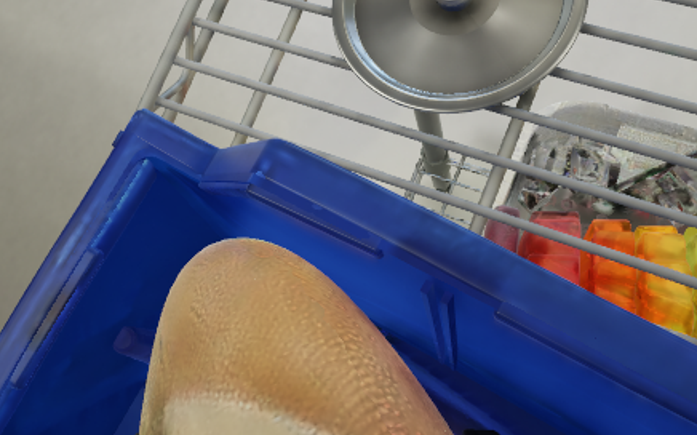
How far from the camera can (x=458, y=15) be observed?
29.6 centimetres

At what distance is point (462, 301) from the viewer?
0.499ft

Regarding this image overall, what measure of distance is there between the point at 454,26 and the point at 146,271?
5.92 inches

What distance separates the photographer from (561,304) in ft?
0.455

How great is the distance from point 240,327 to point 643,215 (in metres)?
0.729

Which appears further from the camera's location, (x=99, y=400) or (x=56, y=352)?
(x=99, y=400)

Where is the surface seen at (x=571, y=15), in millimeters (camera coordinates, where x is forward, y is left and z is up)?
(287, -83, 76)

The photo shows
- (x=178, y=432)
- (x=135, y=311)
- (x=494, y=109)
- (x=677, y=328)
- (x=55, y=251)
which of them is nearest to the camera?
(x=178, y=432)

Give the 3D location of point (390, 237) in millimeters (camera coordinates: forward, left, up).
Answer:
(148, -8, -4)

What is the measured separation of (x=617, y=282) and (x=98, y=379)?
451 millimetres

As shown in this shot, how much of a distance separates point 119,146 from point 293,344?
12.7 centimetres

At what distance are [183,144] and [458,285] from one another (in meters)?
0.115

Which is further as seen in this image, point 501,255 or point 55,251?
point 55,251

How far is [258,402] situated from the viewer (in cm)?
12.4

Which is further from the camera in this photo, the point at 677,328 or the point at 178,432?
the point at 677,328

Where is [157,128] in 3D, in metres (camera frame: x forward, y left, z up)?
(0.230, 0.060, 0.028)

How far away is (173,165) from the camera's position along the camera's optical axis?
225 millimetres

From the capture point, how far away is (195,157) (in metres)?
0.224

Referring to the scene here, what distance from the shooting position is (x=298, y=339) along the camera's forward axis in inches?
5.16

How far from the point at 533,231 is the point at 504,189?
47.2 centimetres

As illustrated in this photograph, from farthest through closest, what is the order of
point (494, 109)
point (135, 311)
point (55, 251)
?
point (494, 109), point (135, 311), point (55, 251)

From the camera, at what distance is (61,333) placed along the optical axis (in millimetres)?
234

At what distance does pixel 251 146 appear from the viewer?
174 millimetres
